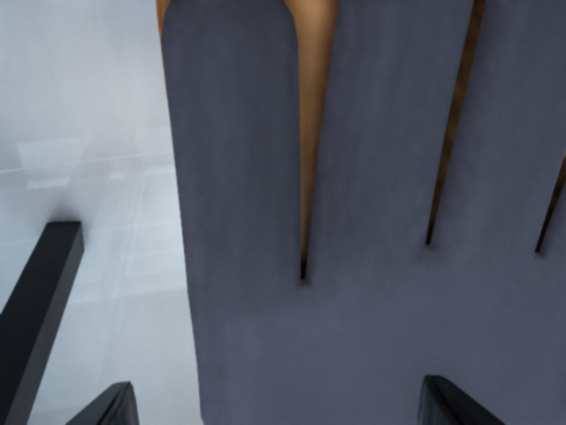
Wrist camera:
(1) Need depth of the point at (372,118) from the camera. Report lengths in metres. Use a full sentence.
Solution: The camera sees the point at (372,118) at a depth of 0.100 meters.
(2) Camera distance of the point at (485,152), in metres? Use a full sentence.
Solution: The point at (485,152) appears at a camera distance of 0.106 meters.
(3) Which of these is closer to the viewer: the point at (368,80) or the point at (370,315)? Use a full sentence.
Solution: Of the point at (368,80) and the point at (370,315), the one in front from the camera's view is the point at (368,80).
